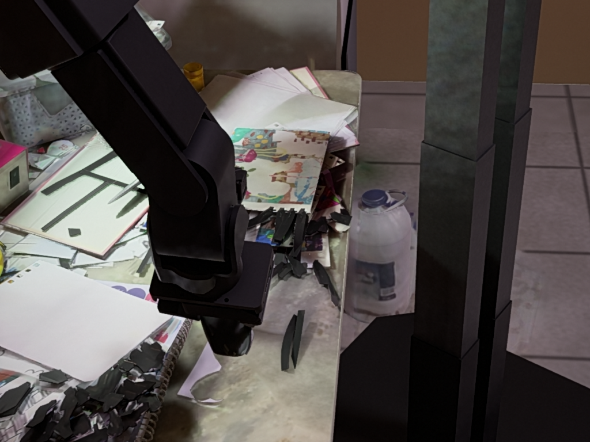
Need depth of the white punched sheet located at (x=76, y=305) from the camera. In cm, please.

The white punched sheet located at (x=76, y=305) sits 118cm from the camera.

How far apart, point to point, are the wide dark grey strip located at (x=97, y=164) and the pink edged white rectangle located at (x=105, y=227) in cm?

The wide dark grey strip located at (x=97, y=164) and the pink edged white rectangle located at (x=105, y=227) are 14cm apart.

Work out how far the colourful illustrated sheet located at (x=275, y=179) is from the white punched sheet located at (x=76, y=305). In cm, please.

A string stretched from the colourful illustrated sheet located at (x=275, y=179) to the white punched sheet located at (x=76, y=305) would measure 33cm.

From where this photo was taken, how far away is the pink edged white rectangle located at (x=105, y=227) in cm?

The distance from the camera to the pink edged white rectangle located at (x=105, y=227) is 133cm.

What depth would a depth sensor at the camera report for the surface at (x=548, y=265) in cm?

Looking through the camera, the surface at (x=548, y=265) is about 247cm away.

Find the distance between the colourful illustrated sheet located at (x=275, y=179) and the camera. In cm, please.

The z-distance from the camera to the colourful illustrated sheet located at (x=275, y=179) is 138cm.

